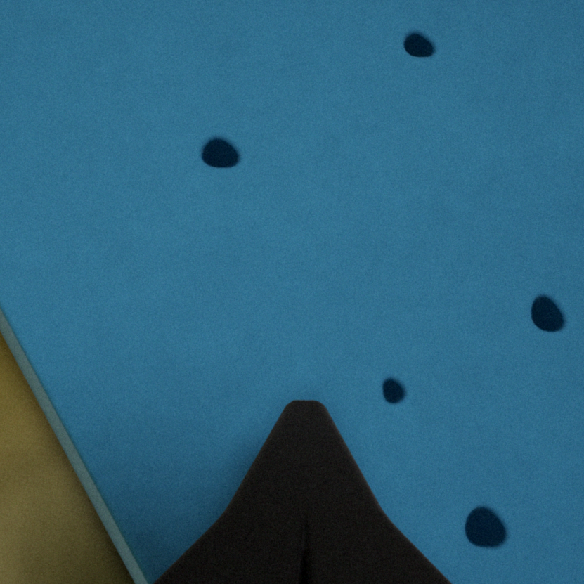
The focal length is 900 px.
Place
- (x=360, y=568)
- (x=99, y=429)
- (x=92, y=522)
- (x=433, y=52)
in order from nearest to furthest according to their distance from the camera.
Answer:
(x=360, y=568)
(x=99, y=429)
(x=92, y=522)
(x=433, y=52)

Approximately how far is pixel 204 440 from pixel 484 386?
52 mm

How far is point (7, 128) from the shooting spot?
0.527 ft

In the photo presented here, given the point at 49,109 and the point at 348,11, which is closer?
the point at 49,109

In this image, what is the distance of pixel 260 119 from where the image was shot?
0.173m

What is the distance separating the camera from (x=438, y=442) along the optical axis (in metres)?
0.158

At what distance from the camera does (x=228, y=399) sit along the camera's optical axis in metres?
0.152

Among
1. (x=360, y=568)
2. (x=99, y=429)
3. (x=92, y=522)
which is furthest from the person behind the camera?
(x=92, y=522)

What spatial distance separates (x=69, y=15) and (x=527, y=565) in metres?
0.131

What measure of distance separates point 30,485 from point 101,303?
40 mm

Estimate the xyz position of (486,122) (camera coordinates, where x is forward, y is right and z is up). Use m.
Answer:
(0.184, 0.040, 0.035)

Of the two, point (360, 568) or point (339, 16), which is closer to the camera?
point (360, 568)

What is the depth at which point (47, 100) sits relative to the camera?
16.4 centimetres

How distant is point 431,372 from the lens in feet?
0.532

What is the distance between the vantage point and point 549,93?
0.190 m

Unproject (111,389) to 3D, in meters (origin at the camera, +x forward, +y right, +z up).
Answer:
(0.148, -0.030, -0.016)

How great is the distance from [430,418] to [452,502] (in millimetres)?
15

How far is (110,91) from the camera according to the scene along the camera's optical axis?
0.168 metres

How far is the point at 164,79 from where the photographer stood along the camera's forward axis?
0.562 ft

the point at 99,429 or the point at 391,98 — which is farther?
the point at 391,98

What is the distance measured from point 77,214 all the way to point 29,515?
0.057 m

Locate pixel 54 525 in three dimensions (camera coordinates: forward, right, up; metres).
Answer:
(0.165, -0.044, -0.043)

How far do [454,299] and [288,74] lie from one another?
5.5 centimetres
